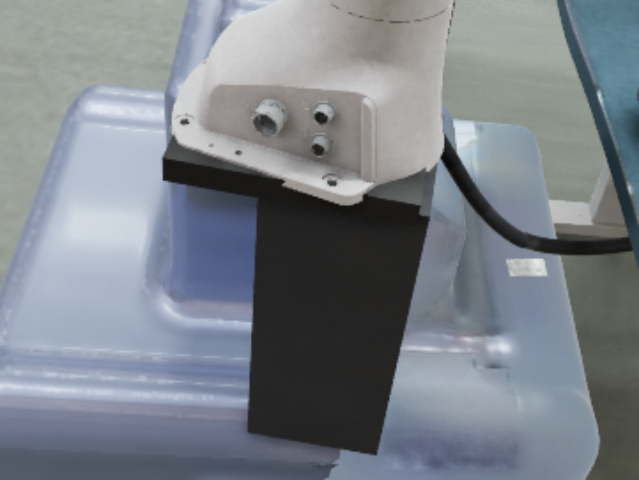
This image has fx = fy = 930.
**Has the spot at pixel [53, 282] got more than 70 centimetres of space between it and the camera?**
Yes

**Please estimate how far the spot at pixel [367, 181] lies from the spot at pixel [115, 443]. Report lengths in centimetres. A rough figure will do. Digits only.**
46

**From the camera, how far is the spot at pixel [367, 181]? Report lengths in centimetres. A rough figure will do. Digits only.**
73

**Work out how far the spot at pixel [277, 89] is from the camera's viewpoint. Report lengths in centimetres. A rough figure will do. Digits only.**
70

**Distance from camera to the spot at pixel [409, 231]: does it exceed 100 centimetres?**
No

